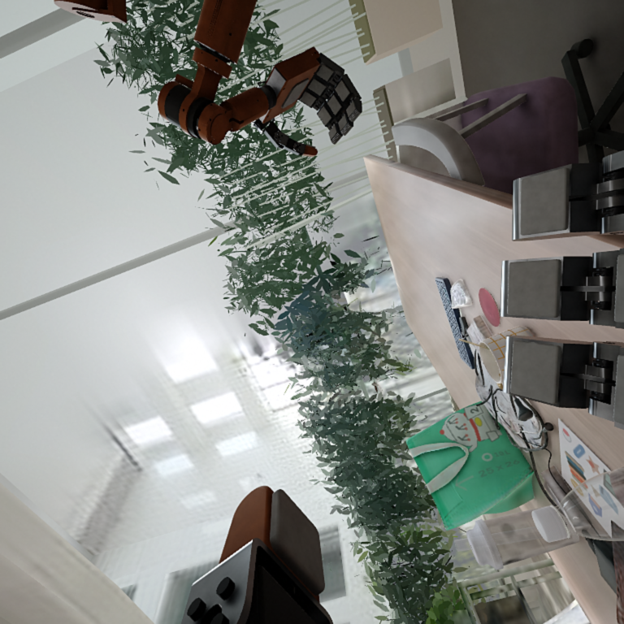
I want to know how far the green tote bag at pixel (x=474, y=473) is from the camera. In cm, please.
about 90.4 centimetres

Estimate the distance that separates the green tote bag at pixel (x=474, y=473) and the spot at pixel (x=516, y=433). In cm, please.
about 15.5 centimetres

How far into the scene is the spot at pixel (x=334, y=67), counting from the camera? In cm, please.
about 77.8 centimetres

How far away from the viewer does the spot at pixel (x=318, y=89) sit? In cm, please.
about 81.6 centimetres

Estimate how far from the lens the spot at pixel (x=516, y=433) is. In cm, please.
about 83.5 centimetres

